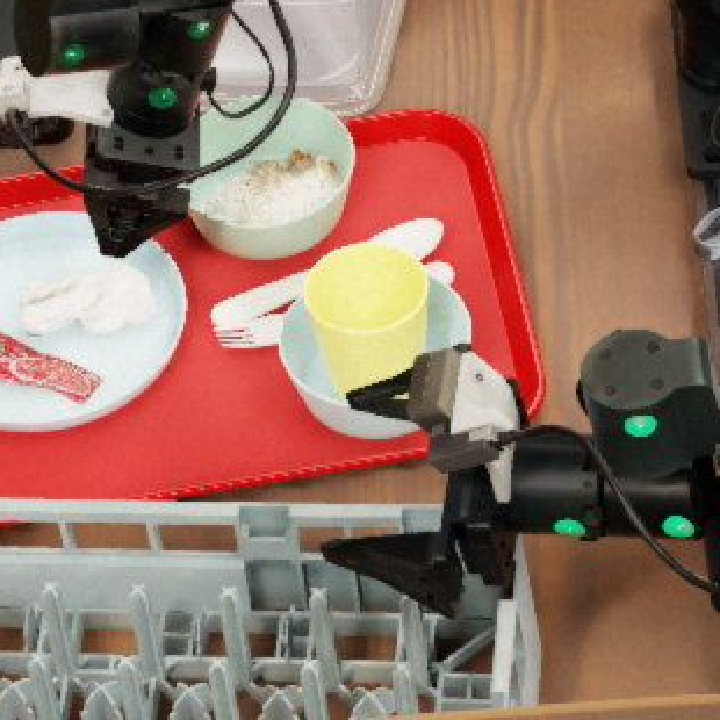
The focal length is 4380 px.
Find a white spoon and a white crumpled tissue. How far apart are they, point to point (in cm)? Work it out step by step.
White spoon: at (228, 310), depth ≈ 279.7 cm
White crumpled tissue: at (112, 310), depth ≈ 280.3 cm
Gap across the image ≈ 7.4 cm
Depth gap = 280.3 - 279.7 = 0.6 cm
Straight-line distance = √(gap across the image² + depth gap²) = √(7.4² + 0.6²) = 7.4 cm
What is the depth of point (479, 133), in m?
2.87
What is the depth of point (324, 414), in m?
2.70
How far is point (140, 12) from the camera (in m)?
2.60
